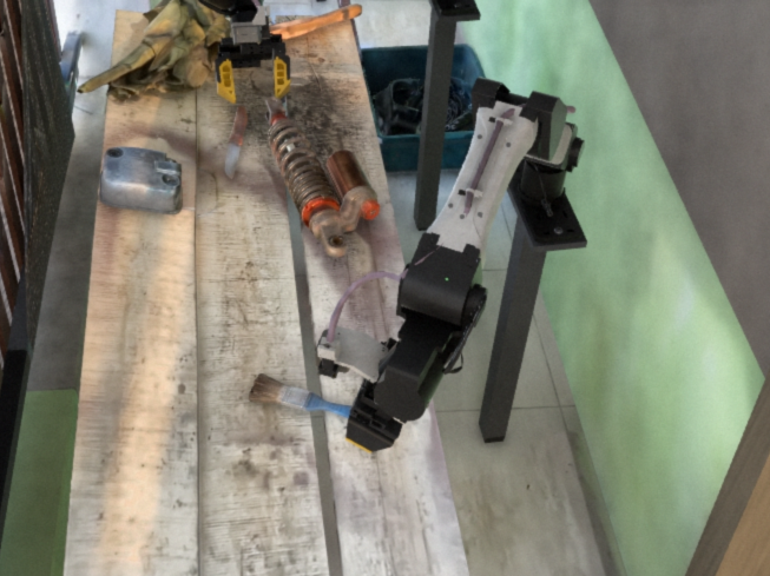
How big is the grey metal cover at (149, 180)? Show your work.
Real size ≈ 11.2 cm
Edges: (100, 174), (181, 184)
Size in pixels = √((181 - 100)² + (184 - 174)²) = 82 px
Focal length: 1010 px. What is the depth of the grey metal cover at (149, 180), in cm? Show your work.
Distance from the camera = focal length · real size / size in pixels = 1010 · 11.2 / 82 = 138.0 cm
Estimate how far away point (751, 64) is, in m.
1.21
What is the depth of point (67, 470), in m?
1.56
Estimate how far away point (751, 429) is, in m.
1.25
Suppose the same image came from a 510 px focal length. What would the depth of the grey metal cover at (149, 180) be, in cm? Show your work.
Distance from the camera = focal length · real size / size in pixels = 510 · 11.2 / 82 = 69.7 cm
